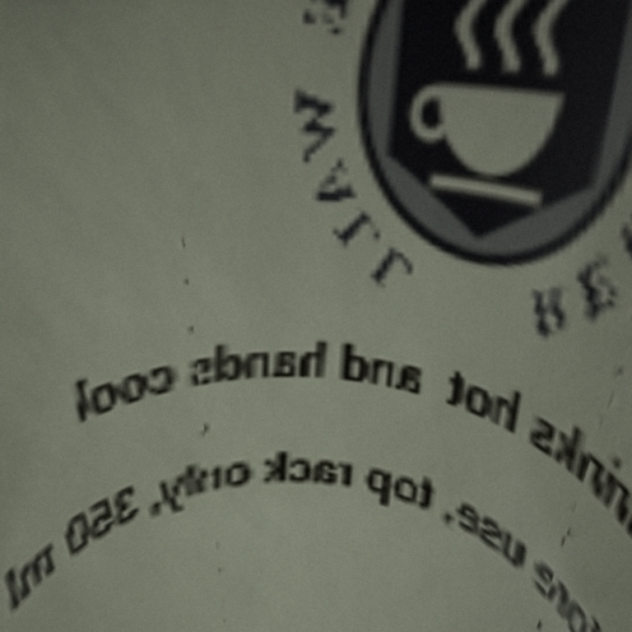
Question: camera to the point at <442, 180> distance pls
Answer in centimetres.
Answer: 7.2

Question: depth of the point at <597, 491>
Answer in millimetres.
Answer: 64

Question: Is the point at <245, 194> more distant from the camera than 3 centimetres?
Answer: Yes.

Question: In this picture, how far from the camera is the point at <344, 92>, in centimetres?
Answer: 7.3

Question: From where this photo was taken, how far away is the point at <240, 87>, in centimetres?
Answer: 7.3

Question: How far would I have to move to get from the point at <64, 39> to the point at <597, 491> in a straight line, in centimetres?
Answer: 6.5

